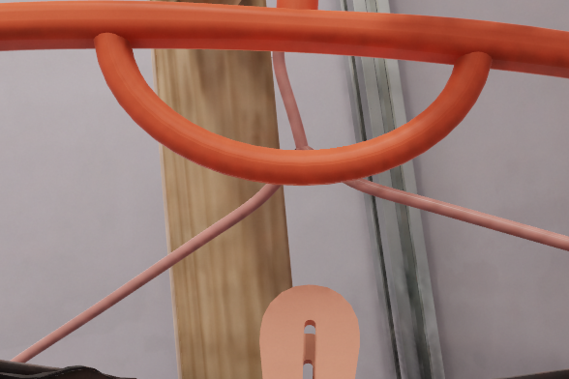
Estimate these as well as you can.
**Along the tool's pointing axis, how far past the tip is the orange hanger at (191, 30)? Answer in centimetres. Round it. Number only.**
4

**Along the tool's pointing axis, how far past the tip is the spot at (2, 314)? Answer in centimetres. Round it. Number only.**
29

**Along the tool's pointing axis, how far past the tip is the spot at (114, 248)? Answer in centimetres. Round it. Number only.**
33

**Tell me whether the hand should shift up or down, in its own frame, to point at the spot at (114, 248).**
down

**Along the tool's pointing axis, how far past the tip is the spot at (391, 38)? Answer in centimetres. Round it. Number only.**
4

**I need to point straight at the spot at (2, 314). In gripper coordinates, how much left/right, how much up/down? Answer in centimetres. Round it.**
left: 20; down: 18

